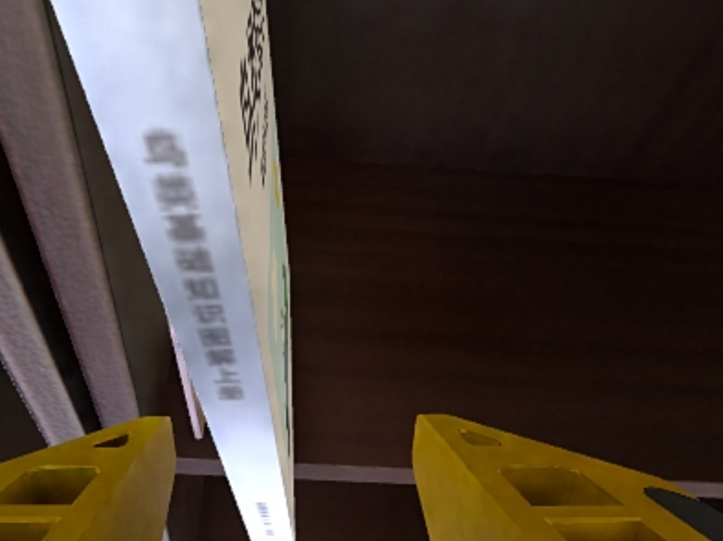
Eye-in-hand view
<question>Is the separation between pixel (375,169) and the camera under 7.2 inches? Return a boolean.</question>
<answer>false</answer>
<question>Give the depth of pixel (13,486) relative to the camera. (in inches) Round it.</question>
<answer>around 2 inches</answer>
<question>which one closer to camera, pixel (323,92) or the white book at (145,11)?</question>
<answer>the white book at (145,11)</answer>
<question>Estimate the camera's range to pixel (318,178). (in inches) Round it.</question>
<answer>around 16 inches</answer>
<question>Looking at this photo, what's the depth of pixel (76,349) in inches? Round it.</question>
<answer>around 6 inches</answer>
<question>How much distance separates the camera from pixel (312,162) in inches? Round it.</question>
<answer>around 17 inches</answer>
<question>How far apart are pixel (76,349) and the white book at (145,11) in real space, point to point in inches? Round it.</question>
<answer>around 5 inches</answer>
